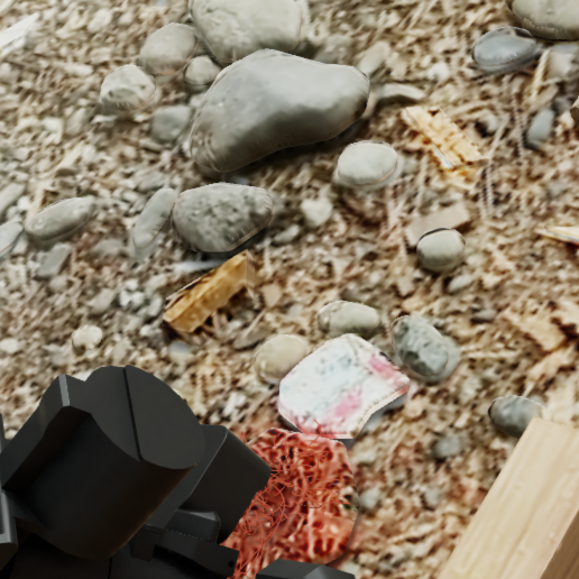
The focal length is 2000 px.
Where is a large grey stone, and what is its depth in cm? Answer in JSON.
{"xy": [264, 88], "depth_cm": 132.8}
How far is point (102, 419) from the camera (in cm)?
80.0
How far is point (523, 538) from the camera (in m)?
0.825
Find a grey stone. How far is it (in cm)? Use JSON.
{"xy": [213, 212], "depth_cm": 129.2}
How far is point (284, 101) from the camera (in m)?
1.317
